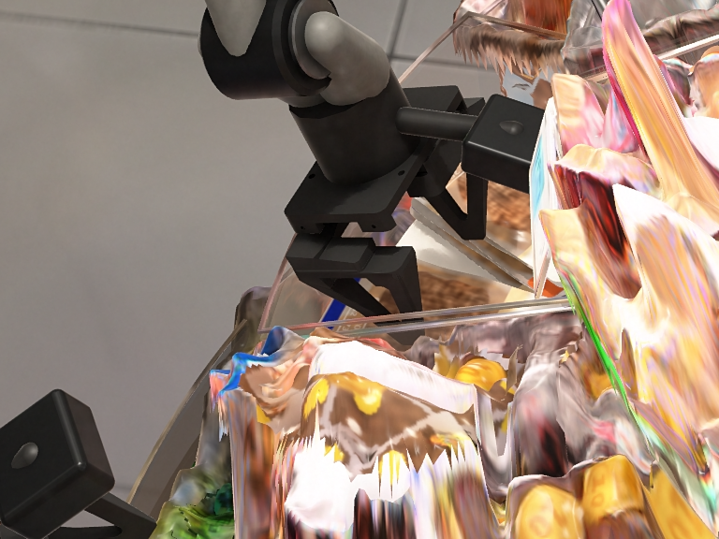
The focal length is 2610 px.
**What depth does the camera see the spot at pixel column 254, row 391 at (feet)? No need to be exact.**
About 4 feet.

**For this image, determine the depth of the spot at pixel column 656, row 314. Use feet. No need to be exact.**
About 3 feet.

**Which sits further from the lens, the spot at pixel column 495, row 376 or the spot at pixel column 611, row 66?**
The spot at pixel column 495, row 376.

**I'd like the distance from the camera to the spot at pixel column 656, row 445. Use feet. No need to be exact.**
About 3 feet.

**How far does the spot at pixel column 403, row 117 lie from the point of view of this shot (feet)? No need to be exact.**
About 4 feet.

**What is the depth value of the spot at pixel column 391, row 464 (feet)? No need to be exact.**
About 4 feet.

